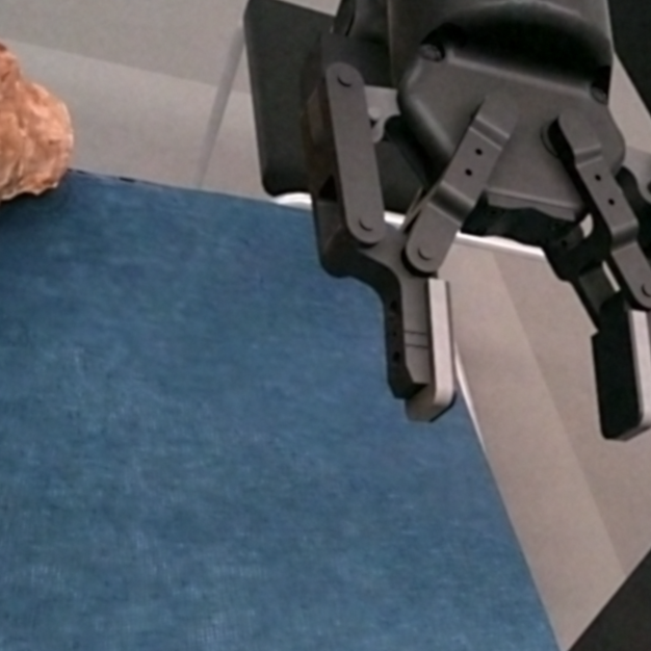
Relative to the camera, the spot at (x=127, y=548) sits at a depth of 58 cm.
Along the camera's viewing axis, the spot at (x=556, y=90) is 37 cm out.
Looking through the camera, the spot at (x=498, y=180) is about 34 cm away.
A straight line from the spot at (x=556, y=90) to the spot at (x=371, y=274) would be 10 cm long.
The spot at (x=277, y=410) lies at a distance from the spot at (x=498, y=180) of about 37 cm.
